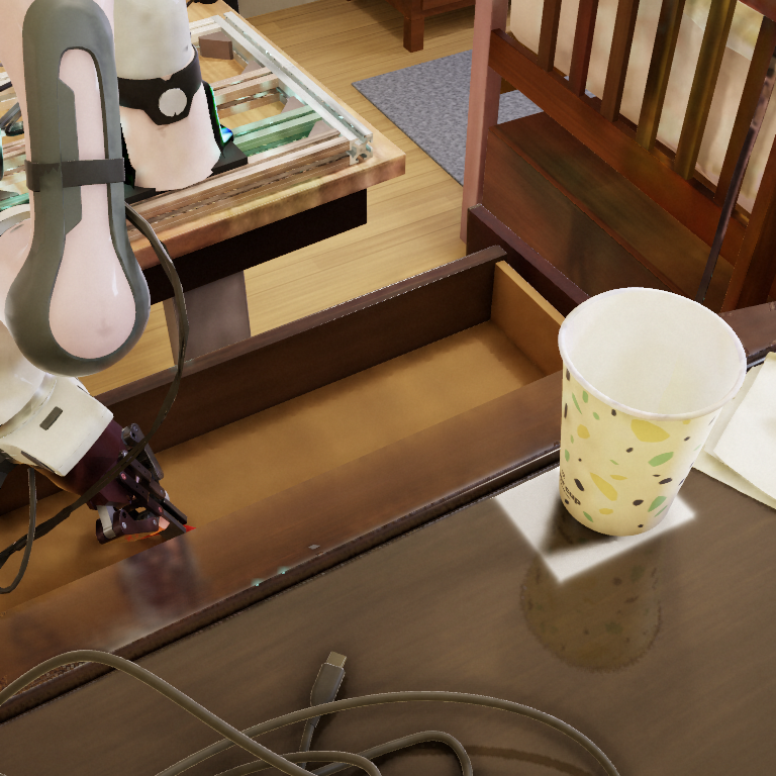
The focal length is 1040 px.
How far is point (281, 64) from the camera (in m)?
1.494
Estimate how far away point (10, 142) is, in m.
1.344
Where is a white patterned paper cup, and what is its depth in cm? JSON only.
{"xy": [625, 484], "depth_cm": 50.9}
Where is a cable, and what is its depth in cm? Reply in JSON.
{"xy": [327, 690], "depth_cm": 47.3}
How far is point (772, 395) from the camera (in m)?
0.612
